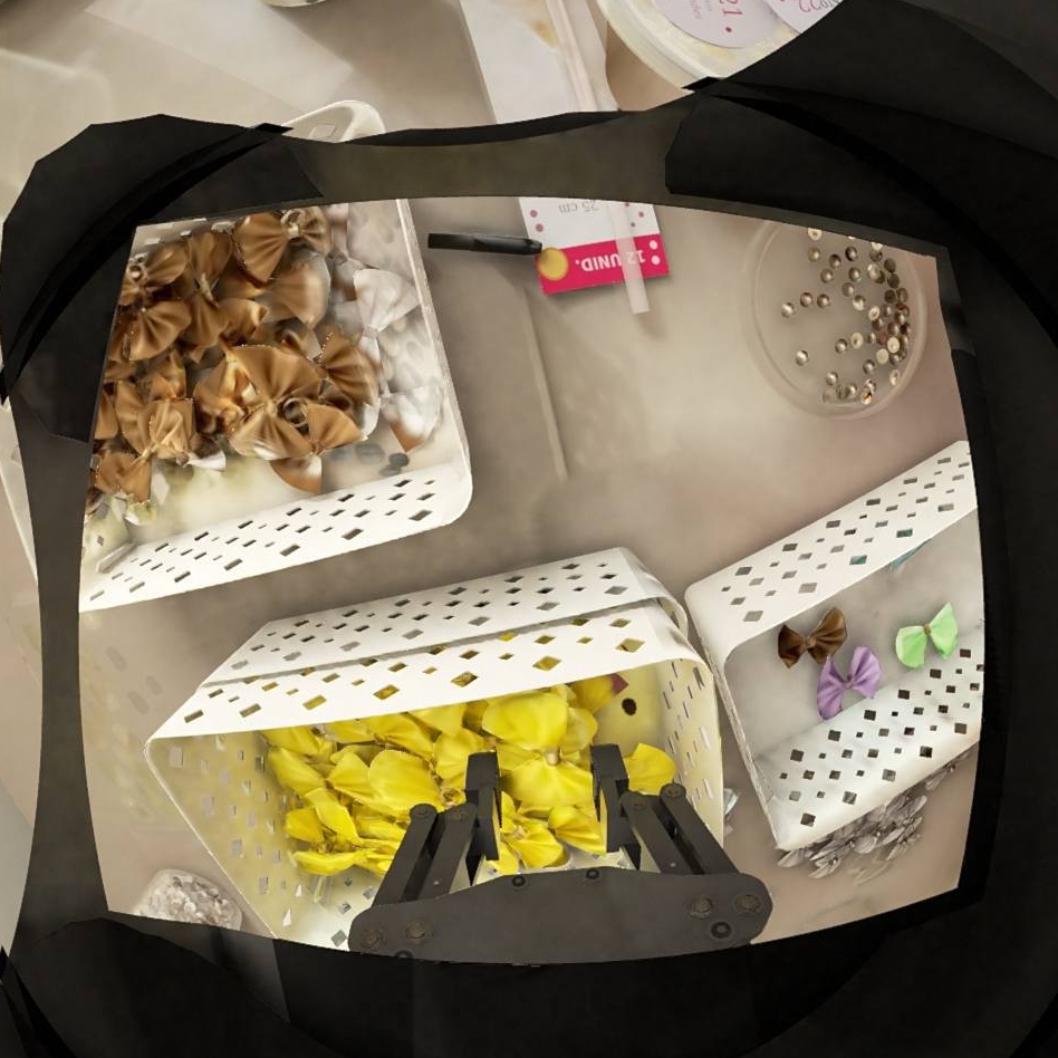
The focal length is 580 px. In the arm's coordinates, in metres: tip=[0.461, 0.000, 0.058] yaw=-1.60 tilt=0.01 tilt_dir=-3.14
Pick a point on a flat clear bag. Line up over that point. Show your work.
Flat clear bag: at (208, 22)
Where the gripper would land: (538, 700)
Error right in the image ≈ -0.128 m
Error up in the image ≈ 0.297 m
Image right, in the arm's axes = (cos(yaw), sin(yaw)) = (cos(-1.60), sin(-1.60)) = (-0.029, -1.000)
Image up, in the arm's axes = (-sin(yaw), cos(yaw)) = (1.000, -0.029)
Move = error right × image right + error up × image up = -0.128 × (-0.029, -1.000) + 0.297 × (1.000, -0.029) = (0.301, 0.119) m
Goal = tip + move = (0.461, 0.000) + (0.301, 0.119) = (0.762, 0.119) m
Length of the move = √(0.301² + 0.119²) = 0.324 m
Lined up to begin with (within 0.02 m)? 0.324 ≥ 0.02, so no
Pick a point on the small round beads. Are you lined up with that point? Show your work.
Small round beads: at (890, 267)
Where the gripper would land: (538, 700)
Error right in the image ≈ 0.169 m
Error up in the image ≈ 0.159 m
Image right, in the arm's axes = (cos(yaw), sin(yaw)) = (cos(-1.60), sin(-1.60)) = (-0.029, -1.000)
Image up, in the arm's axes = (-sin(yaw), cos(yaw)) = (1.000, -0.029)
Move = error right × image right + error up × image up = 0.169 × (-0.029, -1.000) + 0.159 × (1.000, -0.029) = (0.154, -0.174) m
Goal = tip + move = (0.461, 0.000) + (0.154, -0.174) = (0.615, -0.174) m
Length of the move = √(0.154² + (-0.174)²) = 0.232 m
Lined up (within 0.02 m)? 0.232 ≥ 0.02, so no
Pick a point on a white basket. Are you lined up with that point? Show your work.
White basket: at (373, 617)
Where the gripper would land: (538, 700)
Error right in the image ≈ -0.062 m
Error up in the image ≈ 0.024 m
Image right, in the arm's axes = (cos(yaw), sin(yaw)) = (cos(-1.60), sin(-1.60)) = (-0.029, -1.000)
Image up, in the arm's axes = (-sin(yaw), cos(yaw)) = (1.000, -0.029)
Move = error right × image right + error up × image up = -0.062 × (-0.029, -1.000) + 0.024 × (1.000, -0.029) = (0.026, 0.061) m
Goal = tip + move = (0.461, 0.000) + (0.026, 0.061) = (0.487, 0.061) m
Length of the move = √(0.026² + 0.061²) = 0.066 m
Lined up (within 0.02 m)? 0.066 ≥ 0.02, so no
